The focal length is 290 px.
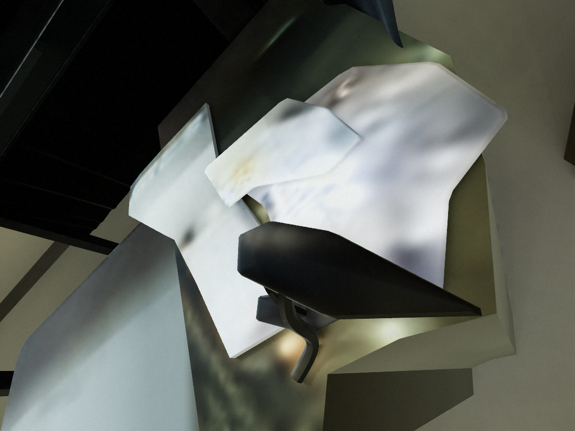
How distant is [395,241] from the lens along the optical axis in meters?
0.145

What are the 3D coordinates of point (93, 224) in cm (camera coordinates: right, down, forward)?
(-89.6, 4.3, 135.5)

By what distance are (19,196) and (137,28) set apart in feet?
2.641

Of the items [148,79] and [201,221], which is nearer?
[201,221]

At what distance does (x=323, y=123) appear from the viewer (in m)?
0.202

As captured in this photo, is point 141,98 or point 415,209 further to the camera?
point 141,98

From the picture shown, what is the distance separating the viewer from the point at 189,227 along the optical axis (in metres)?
0.270

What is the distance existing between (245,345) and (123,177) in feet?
4.171

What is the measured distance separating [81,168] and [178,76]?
53.9 cm

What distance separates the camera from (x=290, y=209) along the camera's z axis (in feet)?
0.644

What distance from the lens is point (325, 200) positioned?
18.0 centimetres

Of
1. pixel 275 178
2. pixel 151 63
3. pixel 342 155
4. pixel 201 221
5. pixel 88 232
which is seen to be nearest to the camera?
pixel 342 155

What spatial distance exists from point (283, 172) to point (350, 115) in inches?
2.31

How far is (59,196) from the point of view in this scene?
1213mm

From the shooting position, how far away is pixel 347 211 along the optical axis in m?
0.168

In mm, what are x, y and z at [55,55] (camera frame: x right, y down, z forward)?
(-220, -153, 279)

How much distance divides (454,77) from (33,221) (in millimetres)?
1515

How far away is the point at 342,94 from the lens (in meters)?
0.211

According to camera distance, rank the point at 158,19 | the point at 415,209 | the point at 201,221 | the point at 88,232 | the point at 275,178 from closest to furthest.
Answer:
the point at 415,209, the point at 275,178, the point at 201,221, the point at 158,19, the point at 88,232

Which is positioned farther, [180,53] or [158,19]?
[180,53]

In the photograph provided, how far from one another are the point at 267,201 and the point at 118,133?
1126mm

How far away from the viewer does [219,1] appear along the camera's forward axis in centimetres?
37.2

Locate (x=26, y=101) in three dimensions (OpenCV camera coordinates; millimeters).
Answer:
(-263, -115, 296)
